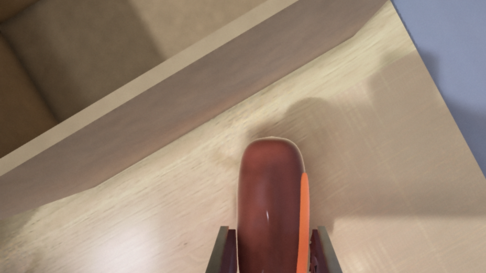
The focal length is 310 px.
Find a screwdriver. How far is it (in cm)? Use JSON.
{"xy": [278, 165], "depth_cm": 11.5}
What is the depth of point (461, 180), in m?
0.166
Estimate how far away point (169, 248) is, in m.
0.168
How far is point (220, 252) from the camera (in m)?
0.114
